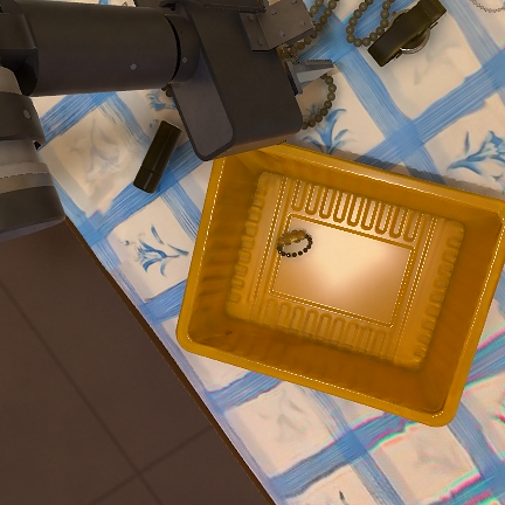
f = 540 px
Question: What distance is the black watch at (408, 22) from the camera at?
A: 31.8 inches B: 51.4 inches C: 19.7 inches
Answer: C

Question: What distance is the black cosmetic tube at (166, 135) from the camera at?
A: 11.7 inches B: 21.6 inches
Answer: B

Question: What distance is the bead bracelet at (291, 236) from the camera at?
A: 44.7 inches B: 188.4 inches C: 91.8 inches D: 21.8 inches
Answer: D

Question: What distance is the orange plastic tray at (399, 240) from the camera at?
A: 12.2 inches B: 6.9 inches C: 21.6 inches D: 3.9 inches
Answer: C

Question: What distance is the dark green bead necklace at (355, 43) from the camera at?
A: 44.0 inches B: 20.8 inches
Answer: B

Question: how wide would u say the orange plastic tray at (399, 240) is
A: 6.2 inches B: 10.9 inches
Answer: B

